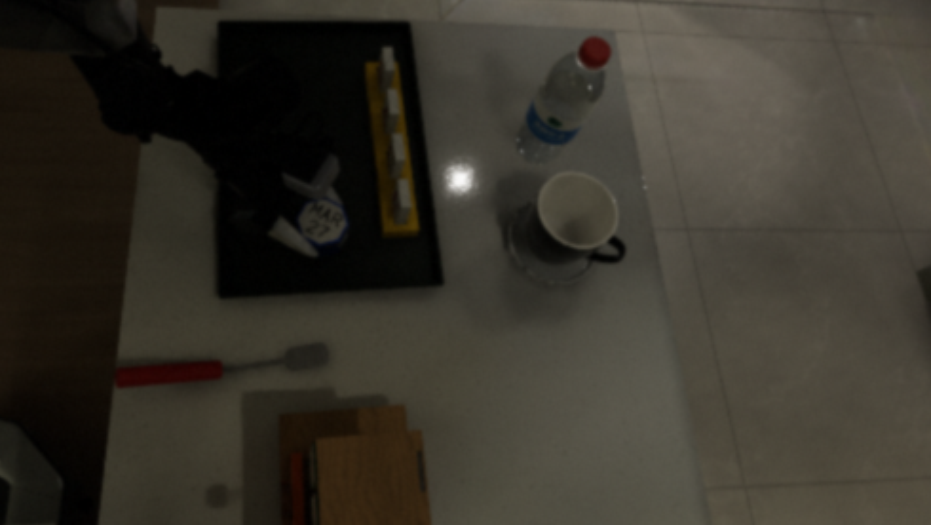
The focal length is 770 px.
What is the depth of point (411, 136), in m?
0.936
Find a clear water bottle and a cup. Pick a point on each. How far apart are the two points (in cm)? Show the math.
Clear water bottle: pixel (536, 134), depth ≈ 88.7 cm
Cup: pixel (570, 229), depth ≈ 90.4 cm
Difference in the image plane ≈ 11.8 cm
Depth difference = 90.4 - 88.7 = 1.7 cm
Distance = √(difference in the image plane² + depth difference²) = √(11.8² + 1.7²) = 11.9 cm
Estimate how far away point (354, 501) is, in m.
0.584
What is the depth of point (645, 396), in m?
0.843
